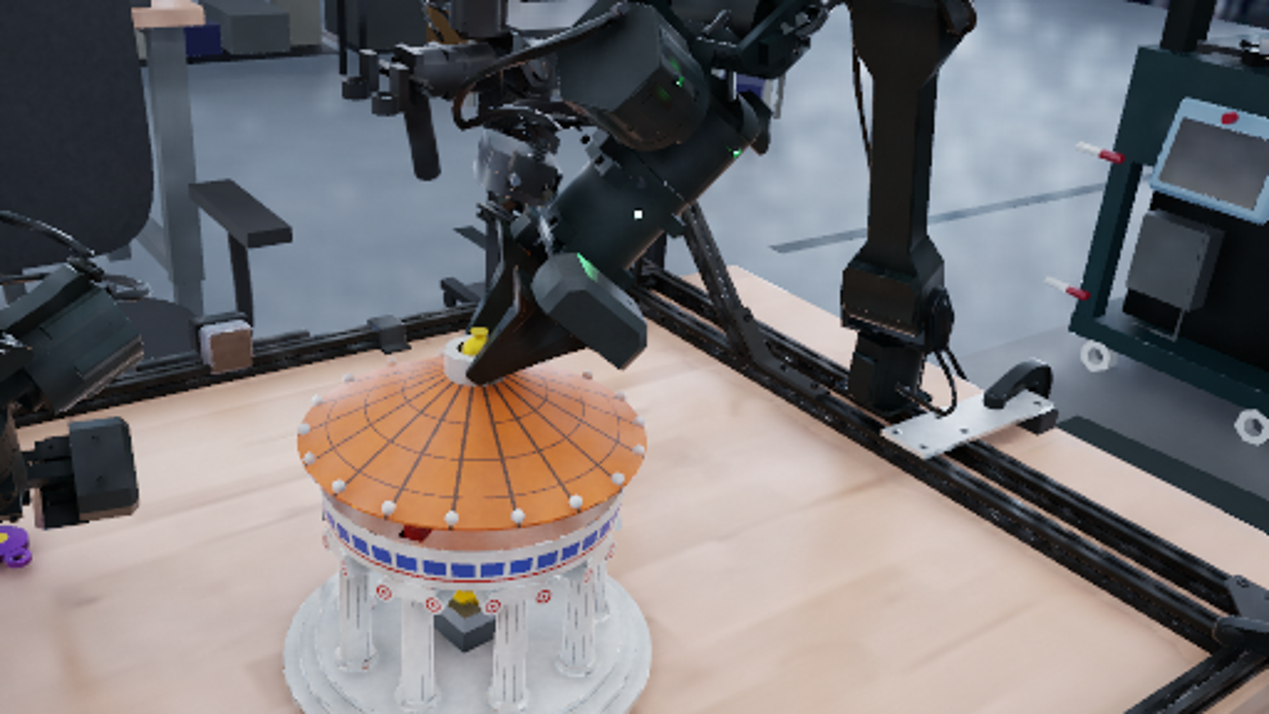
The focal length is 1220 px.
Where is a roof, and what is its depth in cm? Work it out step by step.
Position in the image: (531, 425)
Endpoints: (297, 432), (646, 432)
Apparent size = 646 - 297 = 349 px
Real size: about 20.5 cm
Distance from the camera = focal length * real size / apparent size = 1220 * 20.5 / 349 = 71.7 cm
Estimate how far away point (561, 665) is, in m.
0.752
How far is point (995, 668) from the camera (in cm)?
81.9
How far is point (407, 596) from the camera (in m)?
0.678
